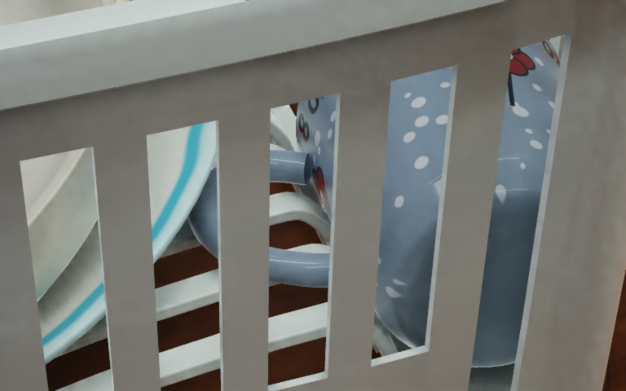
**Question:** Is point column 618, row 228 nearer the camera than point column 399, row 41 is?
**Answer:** no

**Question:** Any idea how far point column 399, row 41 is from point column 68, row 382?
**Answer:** They're about 18.7 centimeters apart.

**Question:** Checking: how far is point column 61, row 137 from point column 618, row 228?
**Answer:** That's roughly 13.4 centimeters.

